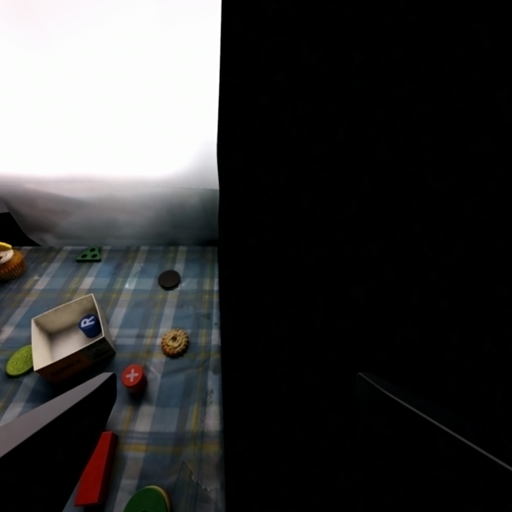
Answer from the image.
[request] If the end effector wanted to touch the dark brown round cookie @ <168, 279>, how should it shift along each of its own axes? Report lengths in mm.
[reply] In the end effector's own frame, reaching the dark brown round cookie @ <168, 279> takes a move of 117 millimetres to the left, 41 millimetres down and 386 millimetres forward.
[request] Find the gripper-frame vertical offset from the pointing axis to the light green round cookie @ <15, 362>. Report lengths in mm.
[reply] The gripper's vertical error to the light green round cookie @ <15, 362>, expressed in its own frame, is 143 millimetres down.
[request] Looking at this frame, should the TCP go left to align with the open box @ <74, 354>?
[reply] Yes
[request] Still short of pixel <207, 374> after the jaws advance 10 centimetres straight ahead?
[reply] Yes
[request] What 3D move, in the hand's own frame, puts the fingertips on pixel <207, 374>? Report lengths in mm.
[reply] In the end effector's own frame, reaching pixel <207, 374> takes a move of 29 millimetres to the left, 158 millimetres down and 257 millimetres forward.
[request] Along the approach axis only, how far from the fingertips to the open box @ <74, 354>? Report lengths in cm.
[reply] Approximately 23.1 centimetres.
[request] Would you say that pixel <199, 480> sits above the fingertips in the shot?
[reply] No.
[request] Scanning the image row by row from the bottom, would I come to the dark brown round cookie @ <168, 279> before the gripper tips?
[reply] No.
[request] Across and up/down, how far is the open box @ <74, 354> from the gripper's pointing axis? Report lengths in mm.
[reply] The sideways and vertical offset from the gripper's axis to the open box @ <74, 354> is 210 millimetres to the left and 112 millimetres down.
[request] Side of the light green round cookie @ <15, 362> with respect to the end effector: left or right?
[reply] I'd say left.
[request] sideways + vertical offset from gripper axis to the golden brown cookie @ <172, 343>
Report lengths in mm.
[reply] Go 87 millimetres to the left and 123 millimetres down.
